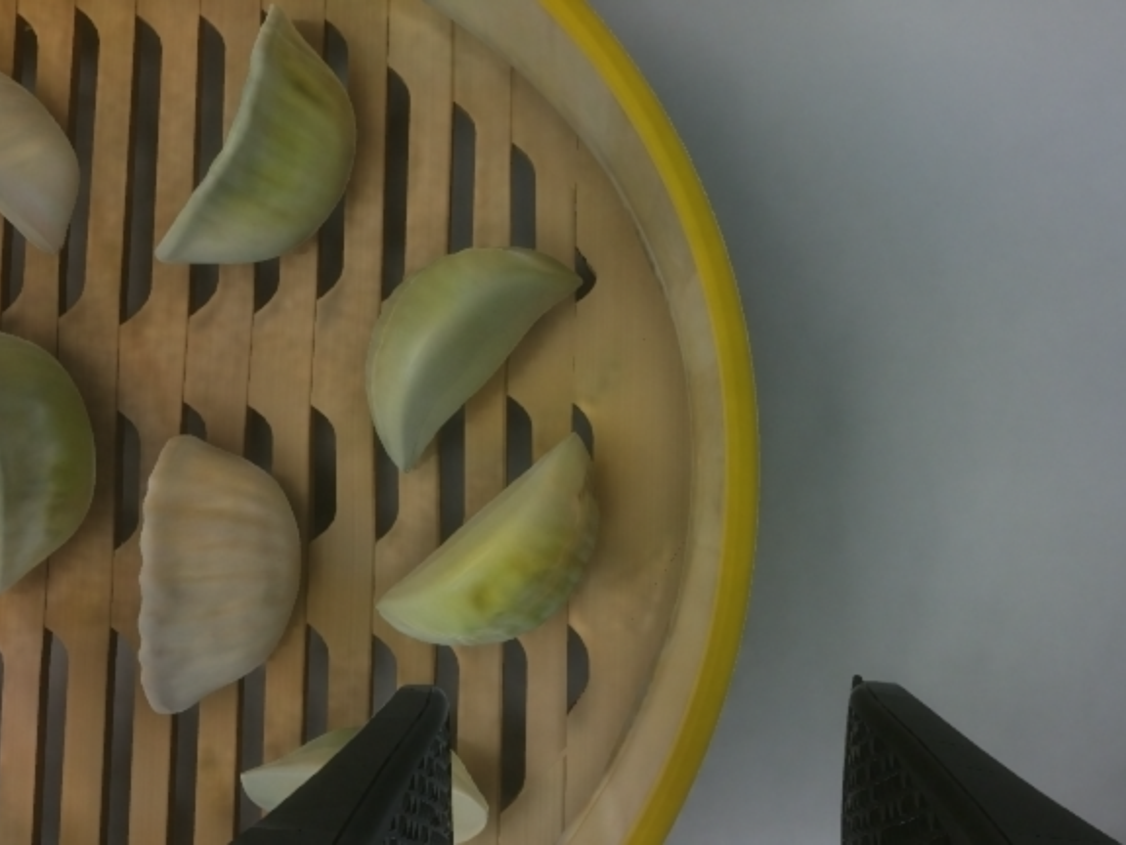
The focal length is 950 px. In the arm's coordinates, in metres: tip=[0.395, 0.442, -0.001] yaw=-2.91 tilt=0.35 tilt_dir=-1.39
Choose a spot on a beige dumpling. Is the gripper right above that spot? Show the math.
Beige dumpling: at (194, 640)
Spot straight below the gripper: (616, 639)
Error right in the picture ≈ -0.083 m
Error up in the picture ≈ 0.002 m
Picture right, in the arm's axes = (cos(yaw), sin(yaw)) = (cos(-2.91), sin(-2.91)) = (-0.973, -0.230)
Picture up, in the arm's axes = (-sin(yaw), cos(yaw)) = (0.230, -0.973)
Move = error right · picture right + error up · picture up = -0.083 · (-0.973, -0.230) + 0.002 · (0.230, -0.973) = (0.081, 0.017) m
Goal = tip + move = (0.395, 0.442) + (0.081, 0.017) = (0.476, 0.459) m
Distance to move = √(0.081² + 0.017²) = 0.083 m
Lined up (within 0.02 m)? 0.083 ≥ 0.02, so no
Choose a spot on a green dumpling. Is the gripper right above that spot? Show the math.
Green dumpling: at (282, 98)
Spot straight below the gripper: (616, 639)
Error right in the picture ≈ -0.067 m
Error up in the picture ≈ 0.108 m
Picture right, in the arm's axes = (cos(yaw), sin(yaw)) = (cos(-2.91), sin(-2.91)) = (-0.973, -0.230)
Picture up, in the arm's axes = (-sin(yaw), cos(yaw)) = (0.230, -0.973)
Move = error right · picture right + error up · picture up = -0.067 · (-0.973, -0.230) + 0.108 · (0.230, -0.973) = (0.090, -0.090) m
Goal = tip + move = (0.395, 0.442) + (0.090, -0.090) = (0.485, 0.352) m
Distance to move = √(0.090² + (-0.090)²) = 0.127 m
Lined up (within 0.02 m)? 0.127 ≥ 0.02, so no
